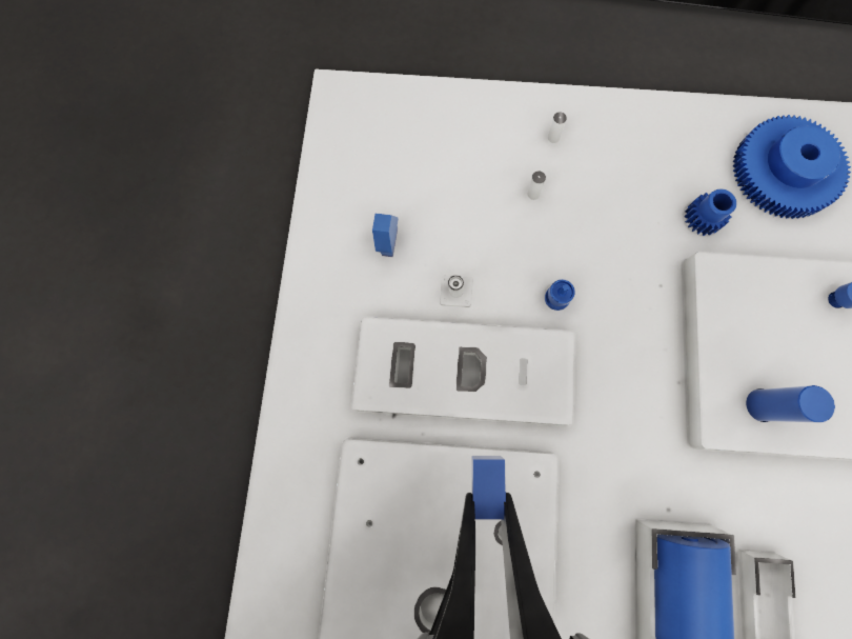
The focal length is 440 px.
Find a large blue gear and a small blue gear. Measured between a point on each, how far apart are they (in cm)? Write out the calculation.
Large blue gear: pixel (794, 148), depth ~ 24.7 cm
Small blue gear: pixel (716, 202), depth ~ 25.1 cm
Offset in the image plane ~ 5.1 cm
Depth offset = 25.1 - 24.7 = 0.4 cm
Total distance = sqrt(offset in the image plane**2 + depth offset**2) = sqrt(5.1**2 + 0.4**2) = 5.1 cm
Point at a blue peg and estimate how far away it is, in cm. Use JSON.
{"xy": [816, 408], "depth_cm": 19.0}
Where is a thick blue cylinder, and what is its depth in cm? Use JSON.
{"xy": [708, 617], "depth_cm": 18.8}
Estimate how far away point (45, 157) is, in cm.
27.4
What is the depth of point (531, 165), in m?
0.27
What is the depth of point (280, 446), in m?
0.23
